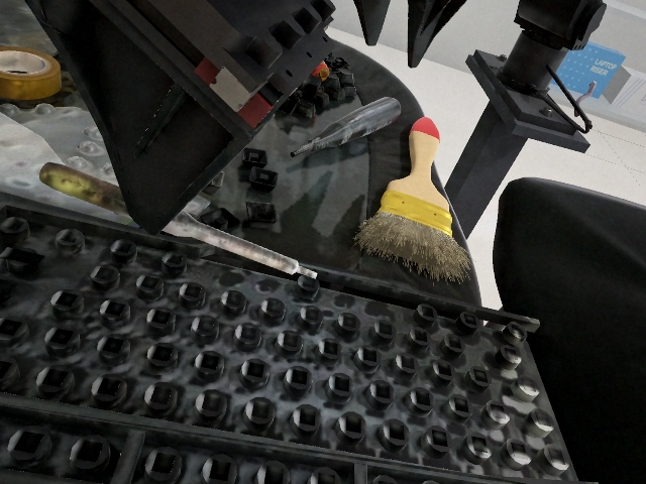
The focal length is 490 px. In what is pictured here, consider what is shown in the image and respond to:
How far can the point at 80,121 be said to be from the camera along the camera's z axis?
321 millimetres

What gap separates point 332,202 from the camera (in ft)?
1.11

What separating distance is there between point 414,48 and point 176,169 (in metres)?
0.27

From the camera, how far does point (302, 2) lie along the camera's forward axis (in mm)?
149

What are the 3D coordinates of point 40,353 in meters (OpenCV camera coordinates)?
(-0.111, 0.044, 0.194)

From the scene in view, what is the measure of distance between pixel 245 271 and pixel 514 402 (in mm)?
152

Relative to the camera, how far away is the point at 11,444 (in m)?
0.16

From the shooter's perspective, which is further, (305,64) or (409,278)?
(409,278)

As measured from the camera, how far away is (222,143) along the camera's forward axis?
15.8 centimetres

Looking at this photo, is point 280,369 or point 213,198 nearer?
point 280,369

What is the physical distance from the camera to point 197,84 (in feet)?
0.42

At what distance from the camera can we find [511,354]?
0.26 meters

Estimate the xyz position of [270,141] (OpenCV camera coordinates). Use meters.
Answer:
(-0.041, -0.078, 0.378)

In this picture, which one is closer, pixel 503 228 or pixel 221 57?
pixel 221 57

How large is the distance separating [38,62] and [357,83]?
0.30 m

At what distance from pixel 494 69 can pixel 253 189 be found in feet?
1.55

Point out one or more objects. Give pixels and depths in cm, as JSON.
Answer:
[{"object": "grey screwdriver", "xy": [359, 122], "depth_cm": 40.6}, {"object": "wooden paintbrush", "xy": [418, 238], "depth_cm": 30.6}, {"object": "loose black keycap", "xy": [264, 212], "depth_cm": 29.4}, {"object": "brown tape roll", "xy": [22, 88], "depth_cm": 32.3}, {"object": "small mottled screwdriver", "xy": [264, 255], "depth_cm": 19.3}]

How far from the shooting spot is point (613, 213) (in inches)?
21.23
